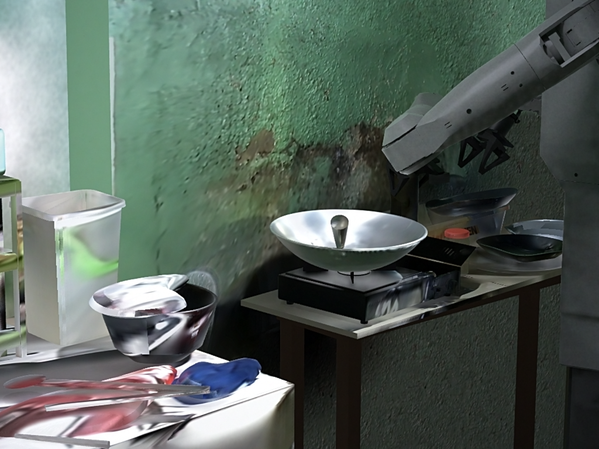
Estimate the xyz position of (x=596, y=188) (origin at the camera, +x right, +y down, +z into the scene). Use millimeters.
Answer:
(629, -76, 3902)

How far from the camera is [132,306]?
3.46 m

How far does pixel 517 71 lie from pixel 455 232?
60.2 centimetres

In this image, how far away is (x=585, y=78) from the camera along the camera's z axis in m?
3.86

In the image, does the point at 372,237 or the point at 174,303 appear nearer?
the point at 174,303

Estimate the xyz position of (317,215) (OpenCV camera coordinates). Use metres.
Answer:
(0.041, -0.020, 4.080)

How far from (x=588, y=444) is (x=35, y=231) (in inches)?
52.13

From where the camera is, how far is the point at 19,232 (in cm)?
352.3

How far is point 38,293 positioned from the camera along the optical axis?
367.5 cm

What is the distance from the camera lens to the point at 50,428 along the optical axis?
125.03 inches

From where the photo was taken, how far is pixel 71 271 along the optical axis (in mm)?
3627

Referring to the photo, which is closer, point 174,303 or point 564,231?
point 174,303

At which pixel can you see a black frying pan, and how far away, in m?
[495,197], 4.526 m

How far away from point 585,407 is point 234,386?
1.01 m

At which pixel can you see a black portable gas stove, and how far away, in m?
(403,287), 3.882 m

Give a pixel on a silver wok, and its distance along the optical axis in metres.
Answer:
[322, 238], 4.050 metres

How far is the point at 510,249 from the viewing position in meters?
4.38

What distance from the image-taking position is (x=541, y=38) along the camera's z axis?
3696 mm

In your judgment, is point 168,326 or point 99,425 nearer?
point 99,425

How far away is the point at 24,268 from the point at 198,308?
1.194 feet
